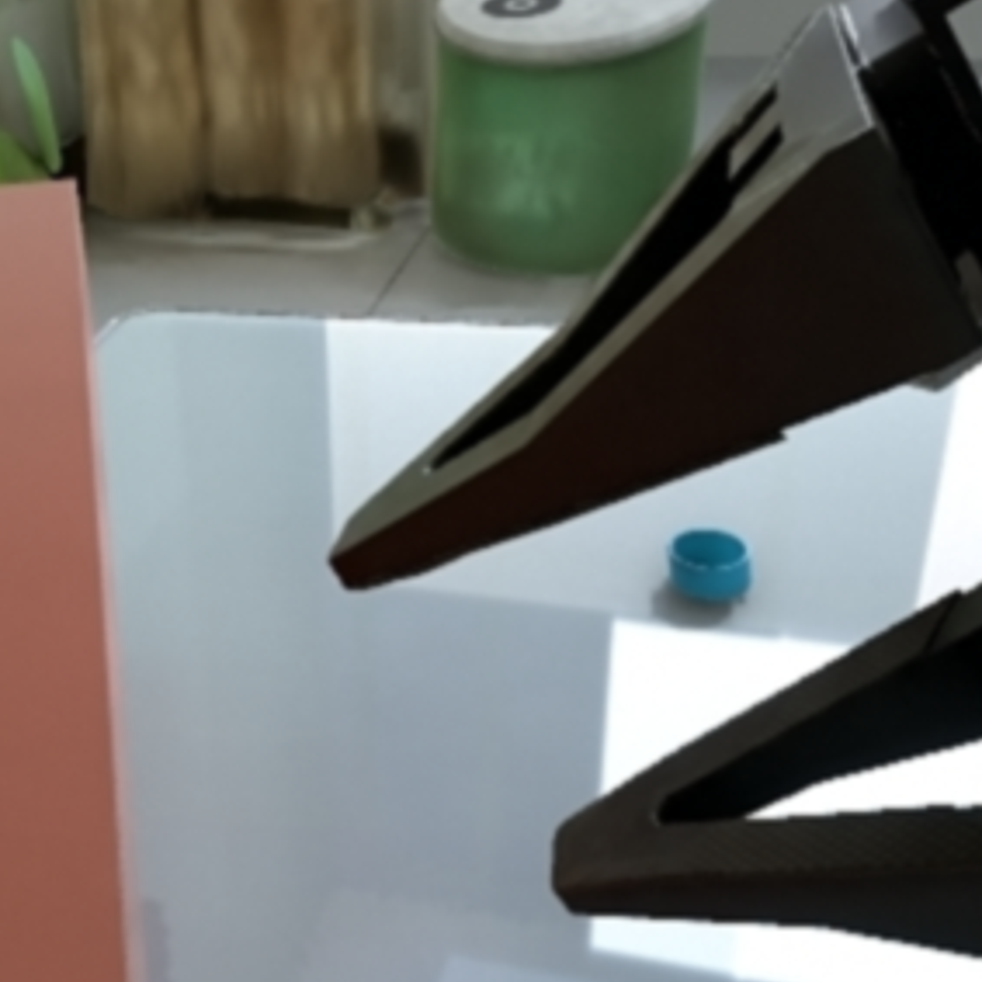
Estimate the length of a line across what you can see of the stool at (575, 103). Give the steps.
True size: about 30.9 cm
Edges: (434, 100), (697, 106)
Size in pixels = sqrt((697 - 434)^2 + (106 - 100)^2) = 263 px
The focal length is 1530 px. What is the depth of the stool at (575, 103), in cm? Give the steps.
Distance from the camera = focal length * true size / size in pixels = 1530 * 30.9 / 263 = 179.8 cm
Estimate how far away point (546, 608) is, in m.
0.387
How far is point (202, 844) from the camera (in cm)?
31.4
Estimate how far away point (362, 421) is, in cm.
49.2
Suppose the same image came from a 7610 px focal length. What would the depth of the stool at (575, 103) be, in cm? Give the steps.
Distance from the camera = focal length * true size / size in pixels = 7610 * 30.9 / 263 = 894.1 cm
